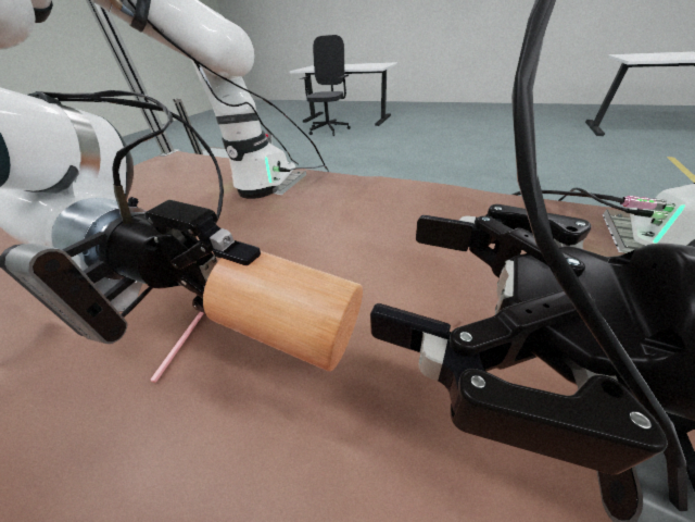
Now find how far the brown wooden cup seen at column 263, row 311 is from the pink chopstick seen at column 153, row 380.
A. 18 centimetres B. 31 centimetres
B
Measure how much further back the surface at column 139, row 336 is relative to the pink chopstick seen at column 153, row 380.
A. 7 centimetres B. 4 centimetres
A
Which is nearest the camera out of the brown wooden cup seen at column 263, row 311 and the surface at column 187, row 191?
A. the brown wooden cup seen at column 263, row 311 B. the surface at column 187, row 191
A
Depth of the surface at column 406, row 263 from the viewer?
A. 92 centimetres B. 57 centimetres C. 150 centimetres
B
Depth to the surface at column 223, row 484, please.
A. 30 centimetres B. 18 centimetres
A
